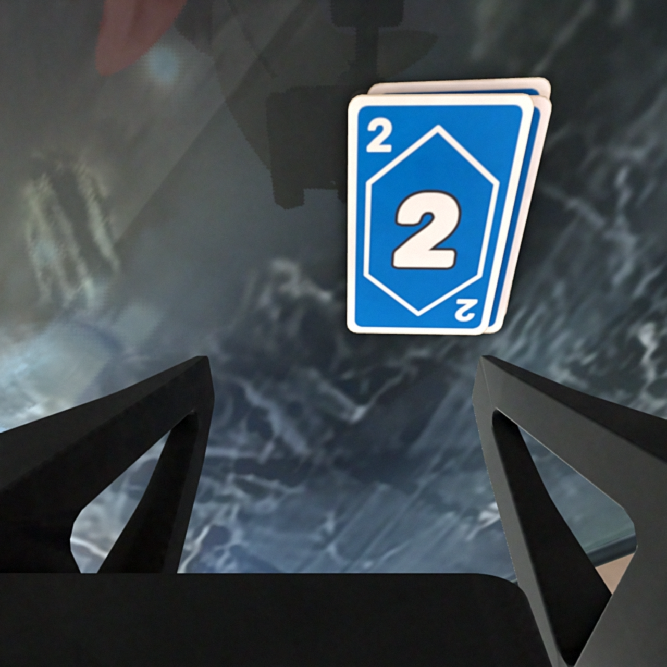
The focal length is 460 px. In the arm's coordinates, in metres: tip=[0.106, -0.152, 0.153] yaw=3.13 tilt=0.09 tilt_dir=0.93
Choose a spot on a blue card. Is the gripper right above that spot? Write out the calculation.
Blue card: at (437, 242)
Where the gripper would land: (349, 266)
Gap right in the picture ≈ 0.031 m
Gap up in the picture ≈ 0.010 m
Picture right, in the arm's axes = (cos(yaw), sin(yaw)) = (cos(3.13), sin(3.13)) = (-1.000, 0.012)
Picture up, in the arm's axes = (-sin(yaw), cos(yaw)) = (-0.012, -1.000)
Move = gap right × picture right + gap up × picture up = 0.031 × (-1.000, 0.012) + 0.010 × (-0.012, -1.000) = (-0.031, -0.010) m
Goal = tip + move = (0.106, -0.152) + (-0.031, -0.010) = (0.075, -0.162) m
Distance to move = √((-0.031)² + (-0.010)²) = 0.033 m
Lined up (within 0.02 m)? 0.033 ≥ 0.02, so no
